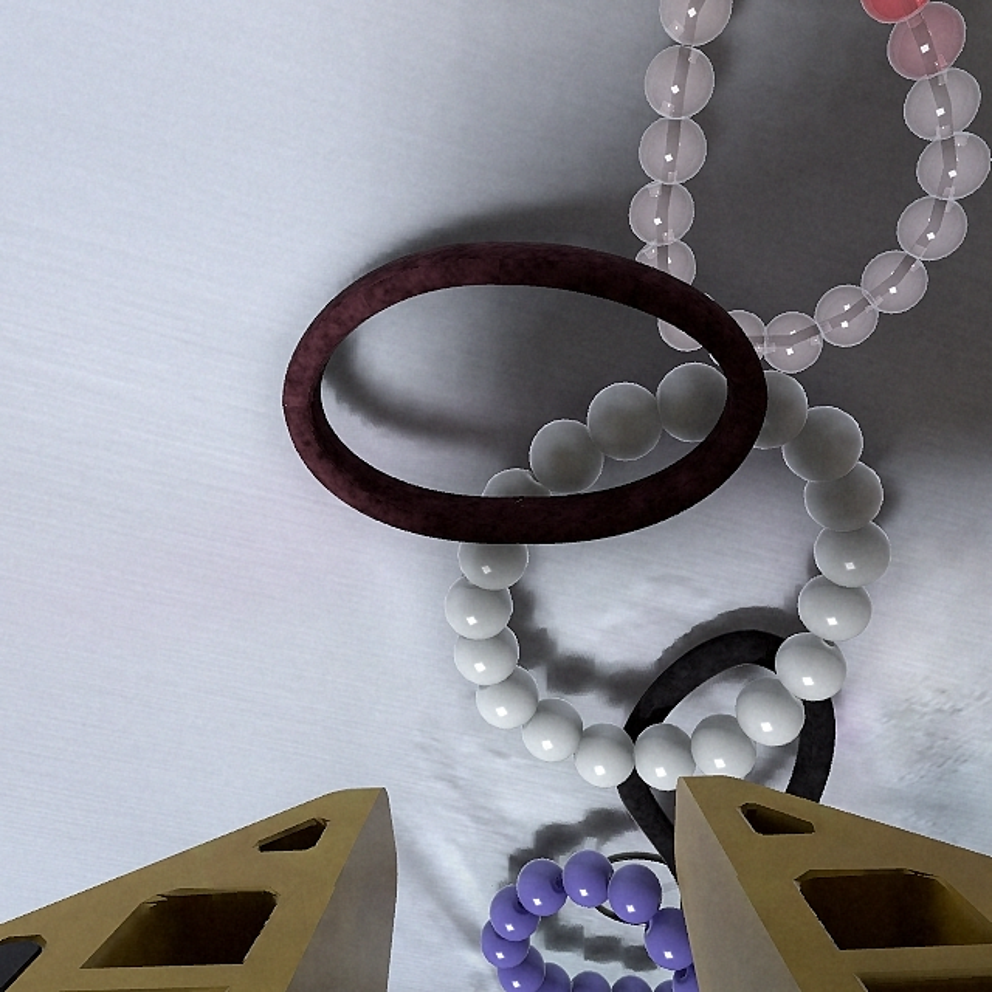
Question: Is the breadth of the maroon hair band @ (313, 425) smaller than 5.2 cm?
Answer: yes

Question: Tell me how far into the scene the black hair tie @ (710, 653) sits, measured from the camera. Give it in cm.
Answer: approximately 13.9 cm

